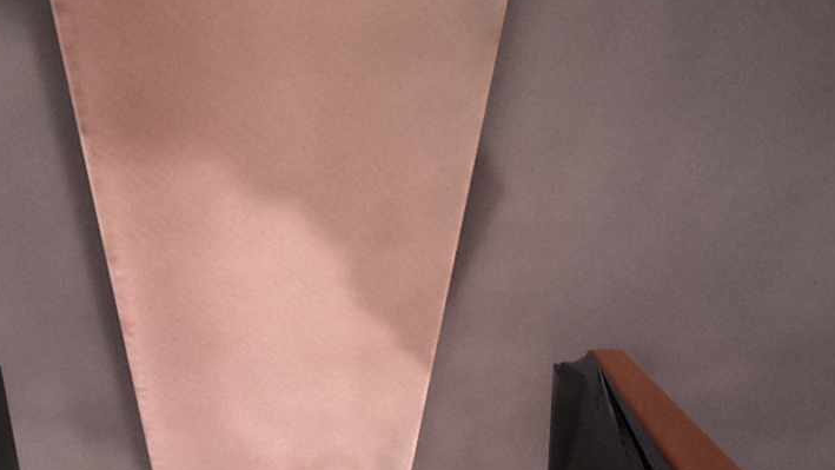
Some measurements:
Q1. What's the approach distance from the fingertips to point (822, 423)?
A: 3.5 centimeters
B: 6.8 centimeters
C: 13.4 centimeters
A1. A

Q2. From the wrist camera's point of view, how high or low is point (771, 108) relative to the gripper's aim?
A: up: 3.8 centimeters
B: down: 3.8 centimeters
A2. A

Q3. For this image, determine the depth of point (771, 108).
A: 5.8 centimeters
B: 13.7 centimeters
C: 20.9 centimeters
D: 8.9 centimeters
A3. D

Q4. is point (771, 108) left of the jaws
A: No
B: Yes
A4. A

Q5. What is the remaining forward travel for the fingers to reach point (441, 342)?
A: 4.4 centimeters
B: 2.9 centimeters
A5. B

Q6. Is point (822, 423) to the gripper's left or to its right?
A: left
B: right
A6. B

